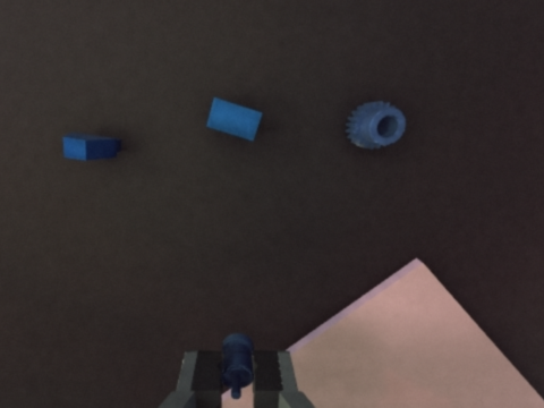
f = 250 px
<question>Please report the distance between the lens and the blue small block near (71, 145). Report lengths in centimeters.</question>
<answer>Approximately 10.0 centimeters</answer>
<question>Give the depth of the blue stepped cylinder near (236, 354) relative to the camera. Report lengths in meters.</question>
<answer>Approximately 0.100 meters</answer>
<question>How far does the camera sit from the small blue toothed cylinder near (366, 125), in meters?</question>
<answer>Approximately 0.122 meters</answer>
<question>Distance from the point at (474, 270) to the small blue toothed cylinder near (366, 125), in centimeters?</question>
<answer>Approximately 12.7 centimeters</answer>
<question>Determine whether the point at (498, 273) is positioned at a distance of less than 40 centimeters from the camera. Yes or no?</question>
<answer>Yes</answer>
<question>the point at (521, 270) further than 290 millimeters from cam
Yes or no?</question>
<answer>No</answer>
